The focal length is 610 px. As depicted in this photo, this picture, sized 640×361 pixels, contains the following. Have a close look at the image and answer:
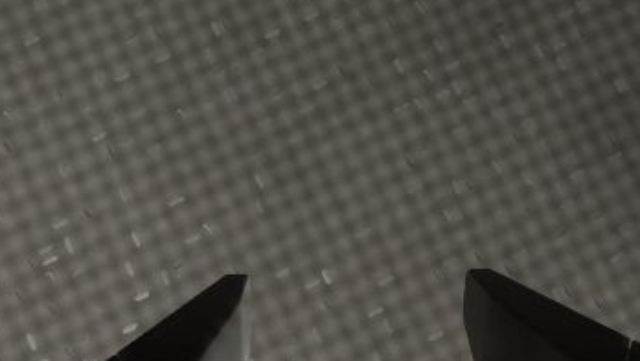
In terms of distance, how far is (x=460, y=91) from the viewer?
230mm

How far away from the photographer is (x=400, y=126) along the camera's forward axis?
22.8 centimetres

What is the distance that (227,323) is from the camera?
8.6 centimetres

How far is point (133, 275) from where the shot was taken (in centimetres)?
22.2

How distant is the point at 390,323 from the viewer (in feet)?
0.722

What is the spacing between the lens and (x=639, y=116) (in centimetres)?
23.0

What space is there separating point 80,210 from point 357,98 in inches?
4.32

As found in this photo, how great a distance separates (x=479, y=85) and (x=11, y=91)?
0.174 metres

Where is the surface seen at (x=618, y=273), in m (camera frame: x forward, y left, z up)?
(0.223, -0.111, -0.035)

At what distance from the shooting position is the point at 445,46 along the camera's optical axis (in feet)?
0.761

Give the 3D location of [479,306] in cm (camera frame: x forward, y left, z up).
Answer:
(10.0, -2.6, -2.1)

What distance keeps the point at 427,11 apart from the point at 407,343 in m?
0.125

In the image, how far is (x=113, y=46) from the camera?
0.232m

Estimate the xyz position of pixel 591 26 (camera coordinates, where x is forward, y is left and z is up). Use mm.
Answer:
(233, -105, 60)

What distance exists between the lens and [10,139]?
8.97 inches
